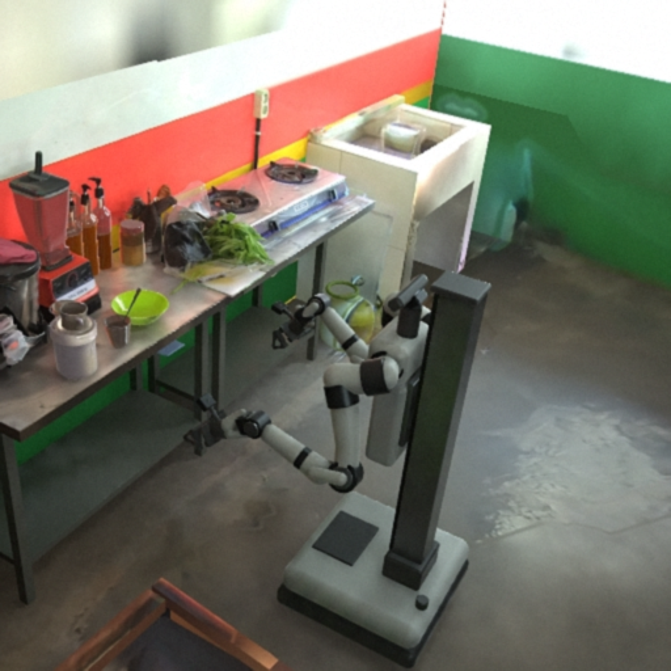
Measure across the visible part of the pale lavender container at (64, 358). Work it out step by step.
Physical size ≈ 11.0 cm
Opposite edges: (56, 360), (96, 357)
Size in pixels = √((96 - 56)² + (360 - 357)²) = 40 px
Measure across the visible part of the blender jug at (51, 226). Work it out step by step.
Physical size ≈ 16.9 cm
Opposite edges: (22, 227), (81, 226)
Size in pixels = √((81 - 22)² + (227 - 226)²) = 59 px
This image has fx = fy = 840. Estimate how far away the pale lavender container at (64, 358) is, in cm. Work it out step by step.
Depth = focal length · physical size / size in pixels = 840 · 11.0 / 40 = 231.0 cm
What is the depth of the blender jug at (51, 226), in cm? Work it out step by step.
Depth = focal length · physical size / size in pixels = 840 · 16.9 / 59 = 240.6 cm
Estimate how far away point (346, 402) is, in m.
2.18
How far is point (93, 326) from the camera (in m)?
2.35
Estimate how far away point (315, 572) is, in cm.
262.1
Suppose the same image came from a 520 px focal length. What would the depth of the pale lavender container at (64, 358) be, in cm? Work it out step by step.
Depth = focal length · physical size / size in pixels = 520 · 11.0 / 40 = 143.0 cm
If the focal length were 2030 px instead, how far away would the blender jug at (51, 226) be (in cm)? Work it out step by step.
Depth = focal length · physical size / size in pixels = 2030 · 16.9 / 59 = 581.5 cm
